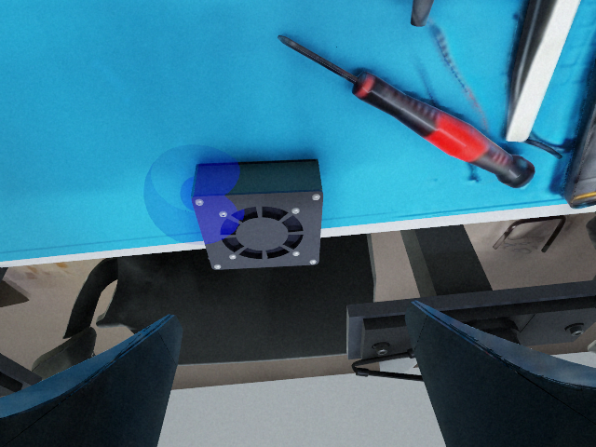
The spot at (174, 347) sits 139 millimeters from the camera.
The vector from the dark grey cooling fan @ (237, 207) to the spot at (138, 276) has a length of 767 millimeters.
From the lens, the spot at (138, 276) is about 867 millimeters away.
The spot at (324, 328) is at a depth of 1115 millimeters.
